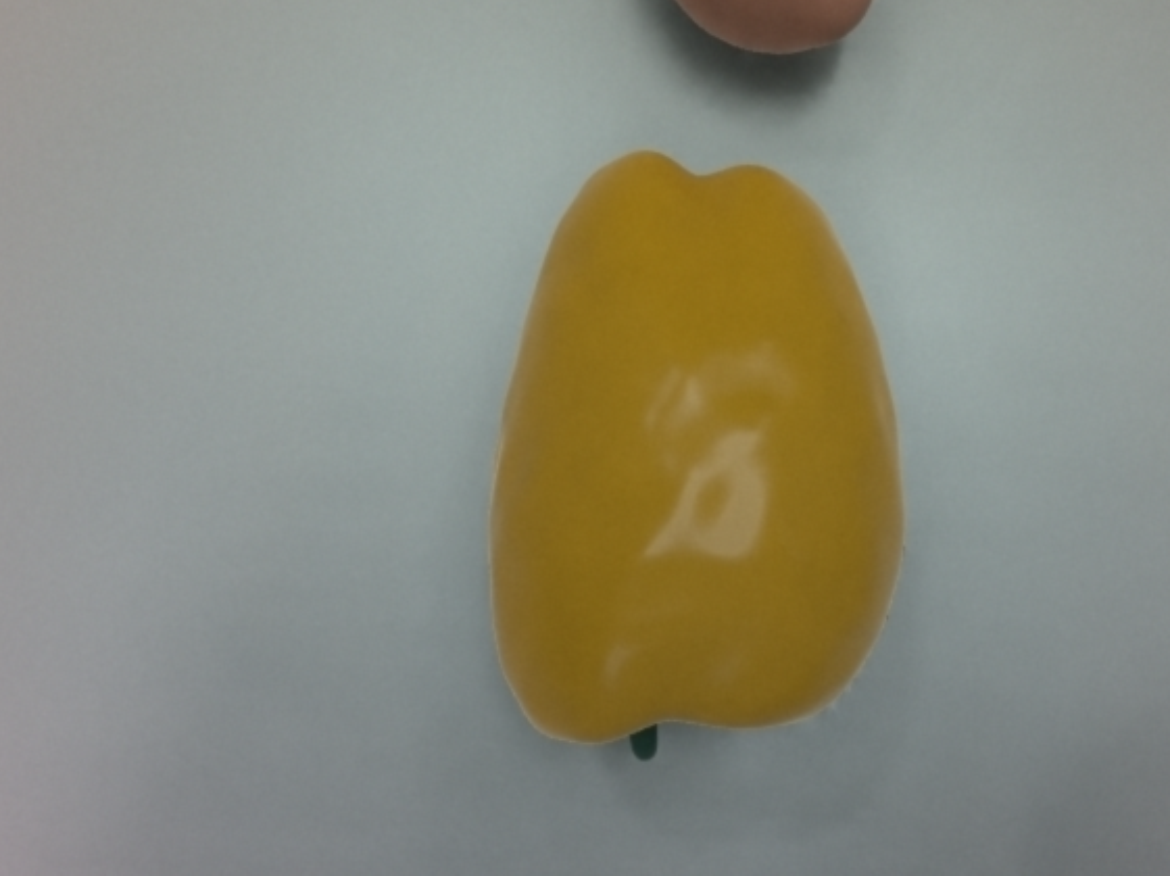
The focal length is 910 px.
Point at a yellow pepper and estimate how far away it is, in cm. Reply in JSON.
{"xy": [693, 476], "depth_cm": 13.3}
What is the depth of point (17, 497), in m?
0.206
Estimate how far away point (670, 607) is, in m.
0.132
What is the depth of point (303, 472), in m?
0.207
